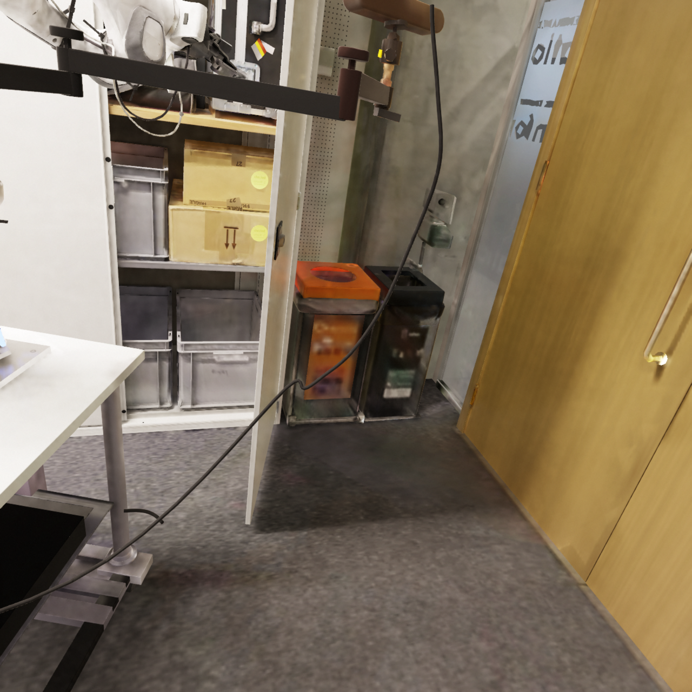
[request] I need the actual distance from the cardboard box at pixel (209,187) to the open cupboard door at pixel (270,366), not the on-screen one. Measure in metres. Just the number.
[reply] 0.70
[request] How far is the cardboard box at pixel (209,187) from me, looking through this camera? Measure in metres. Just the number.
[reply] 1.78
[request] What is the distance between the camera and the open cupboard door at pixel (270,366)? Measure in metres. Just the number.
[reply] 1.60
[request] Distance of the spot at pixel (203,201) from the lens? Measure in metres. Just the number.
[reply] 1.79
[request] Determine the distance from the spot at pixel (484,678) to the spot at pixel (272,36). Measure in metres. Just the number.
[reply] 2.06
[request] How far is the spot at pixel (598,330) from me, looking through this camera? Measure in metres. Just the number.
[reply] 1.63
